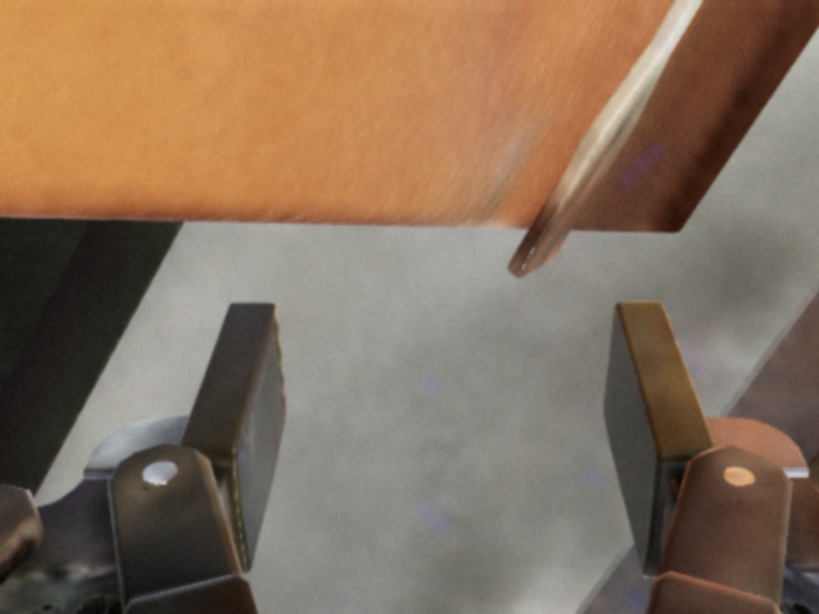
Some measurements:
Prompt: Is point (628, 82) sitting left or right of the fingertips?
Response: right

Prompt: What side-to-side motion aligns the claw with point (604, 207) (mm)?
Response: right by 38 mm

Prompt: How far does the hand need to go straight ahead to be even with point (628, 82) (mm)?
Response: 22 mm

Prompt: how far till the fingertips are even with point (604, 207)
[mm]
Response: 75 mm

